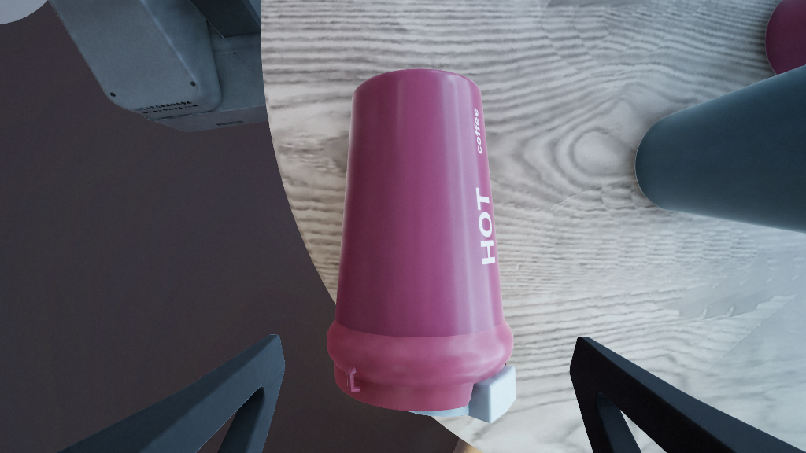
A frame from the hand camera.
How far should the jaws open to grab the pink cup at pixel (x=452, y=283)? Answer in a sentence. To fit around the pink cup at pixel (x=452, y=283), the fingers should spread 2.6 inches.
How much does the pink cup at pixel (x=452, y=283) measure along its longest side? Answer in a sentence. Taking its longest dimension, the pink cup at pixel (x=452, y=283) measures about 4.2 inches.
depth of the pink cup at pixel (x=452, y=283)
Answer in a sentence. The pink cup at pixel (x=452, y=283) has a depth from the camera of 5.4 inches.
